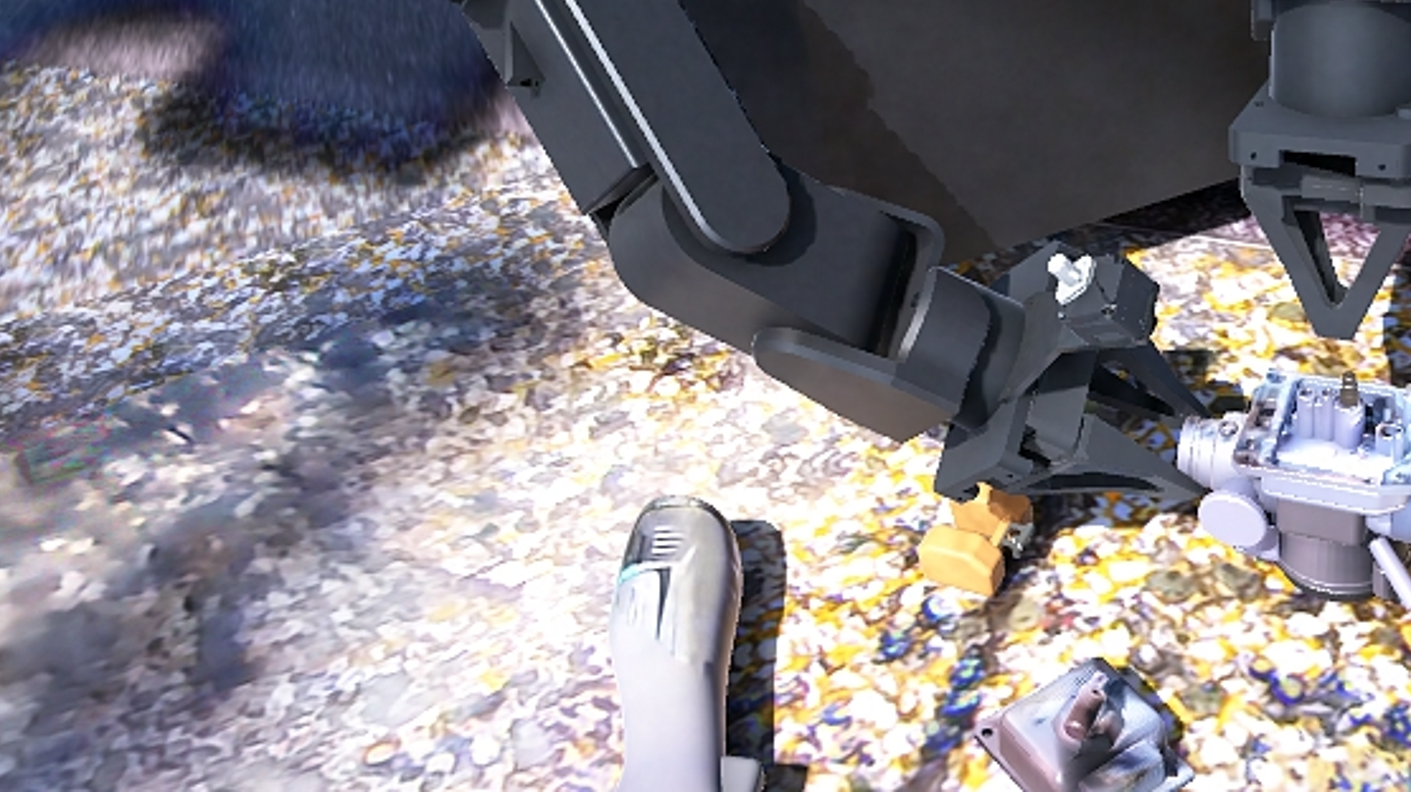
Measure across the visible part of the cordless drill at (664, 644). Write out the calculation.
Physical size ≈ 5.2 cm
Opposite edges: (609, 647), (733, 642)
Size in pixels = √((733 − 609)² + (647 − 642)²) = 124 px
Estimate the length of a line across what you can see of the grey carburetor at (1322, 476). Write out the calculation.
Physical size ≈ 8.9 cm
Opposite edges: (1303, 591), (1339, 376)
Size in pixels = √((1339 − 1303)² + (591 − 376)²) = 218 px
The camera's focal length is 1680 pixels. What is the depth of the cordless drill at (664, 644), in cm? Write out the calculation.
Depth = focal length × physical size ÷ size in pixels = 1680 × 5.2 ÷ 124 = 70.5 cm
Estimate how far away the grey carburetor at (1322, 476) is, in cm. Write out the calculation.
Depth = focal length × physical size ÷ size in pixels = 1680 × 8.9 ÷ 218 = 68.6 cm
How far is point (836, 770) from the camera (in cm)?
67.6
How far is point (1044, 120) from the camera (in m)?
0.820
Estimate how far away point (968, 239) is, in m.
0.849
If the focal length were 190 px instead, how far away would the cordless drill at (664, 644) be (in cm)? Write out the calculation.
Depth = focal length × physical size ÷ size in pixels = 190 × 5.2 ÷ 124 = 8.0 cm
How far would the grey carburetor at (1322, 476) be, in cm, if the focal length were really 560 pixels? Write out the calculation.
Depth = focal length × physical size ÷ size in pixels = 560 × 8.9 ÷ 218 = 22.9 cm
